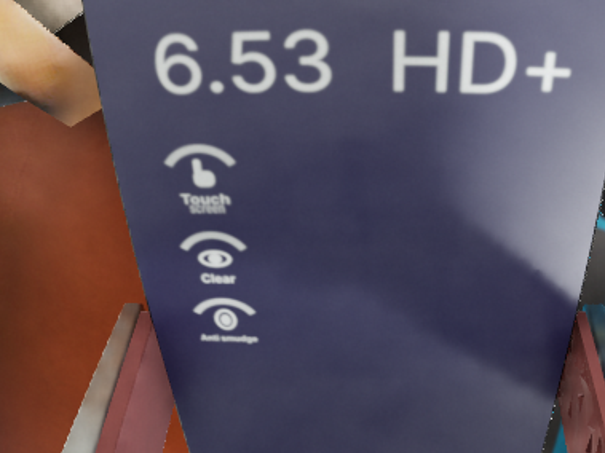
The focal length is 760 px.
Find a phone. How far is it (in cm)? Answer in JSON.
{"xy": [326, 350], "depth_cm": 13.3}
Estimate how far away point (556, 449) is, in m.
0.212
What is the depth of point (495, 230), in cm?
11.6
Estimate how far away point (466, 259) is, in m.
0.120
